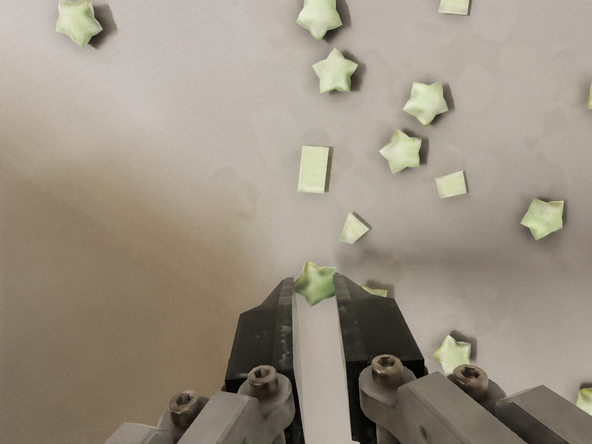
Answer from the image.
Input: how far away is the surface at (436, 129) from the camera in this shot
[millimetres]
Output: The surface at (436, 129) is at a depth of 149 mm.
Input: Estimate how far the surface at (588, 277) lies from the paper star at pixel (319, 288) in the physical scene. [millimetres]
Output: The distance of the paper star at pixel (319, 288) from the surface at (588, 277) is about 114 mm.
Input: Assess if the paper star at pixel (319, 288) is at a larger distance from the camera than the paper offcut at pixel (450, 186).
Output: No
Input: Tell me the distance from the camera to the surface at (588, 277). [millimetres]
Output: From the lens, the surface at (588, 277) is about 159 mm away.
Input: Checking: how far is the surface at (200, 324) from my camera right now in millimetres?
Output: The depth of the surface at (200, 324) is 164 mm.
